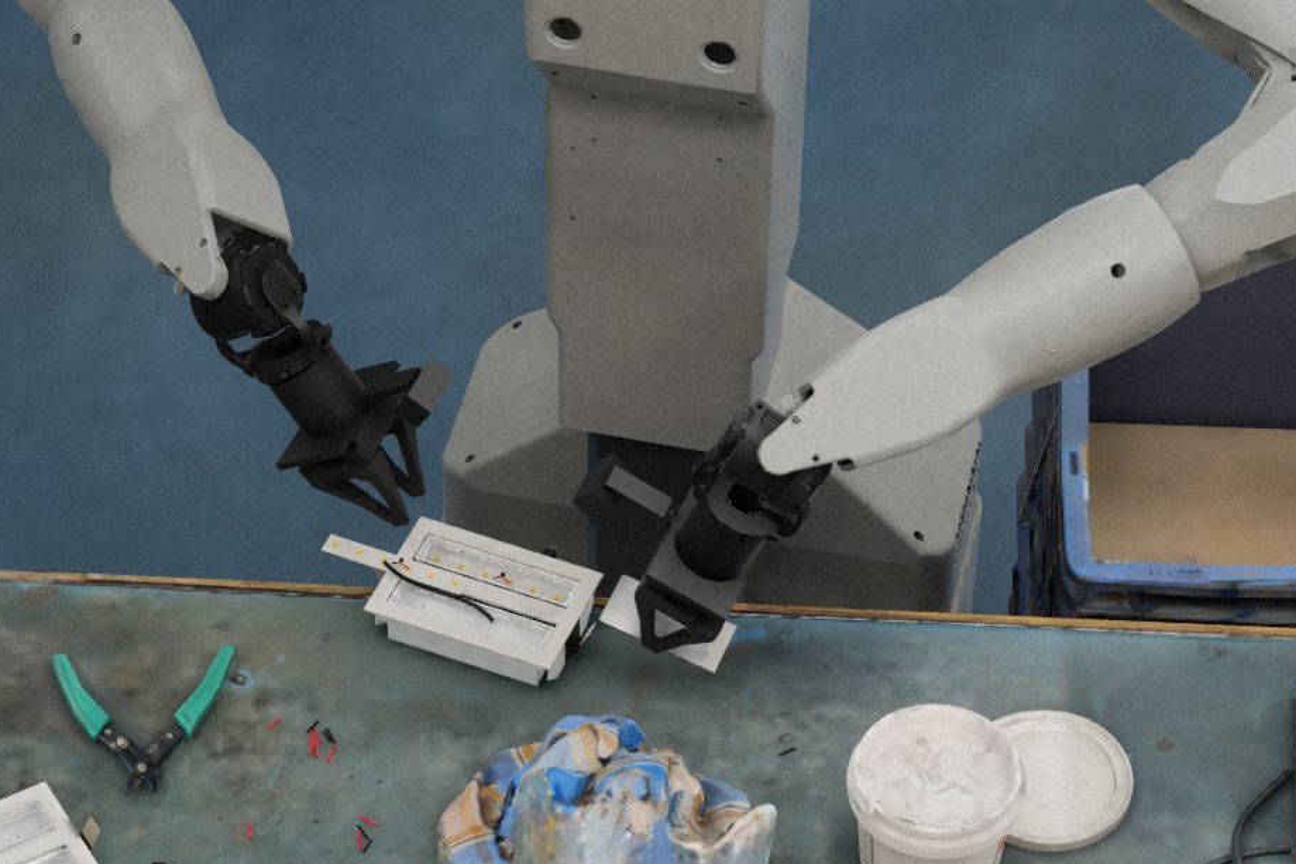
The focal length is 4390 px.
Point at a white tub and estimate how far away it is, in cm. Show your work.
Pixel: (938, 821)
Endpoints: (859, 822), (1026, 792)
Apparent span = sqrt((1026 - 859)**2 + (822 - 792)**2) = 170 px
True span ~ 12.2 cm
Depth = focal length * true span / apparent span = 4390 * 12.2 / 170 = 315.0 cm
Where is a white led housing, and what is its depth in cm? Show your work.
Pixel: (525, 623)
Endpoints: (463, 662), (501, 541)
Apparent span = sqrt((501 - 463)**2 + (662 - 541)**2) = 127 px
True span ~ 10.2 cm
Depth = focal length * true span / apparent span = 4390 * 10.2 / 127 = 352.6 cm
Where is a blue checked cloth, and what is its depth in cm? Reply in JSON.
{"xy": [550, 856], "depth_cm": 306.4}
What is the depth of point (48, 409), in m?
4.607
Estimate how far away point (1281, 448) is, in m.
3.811
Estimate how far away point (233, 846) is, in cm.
319.7
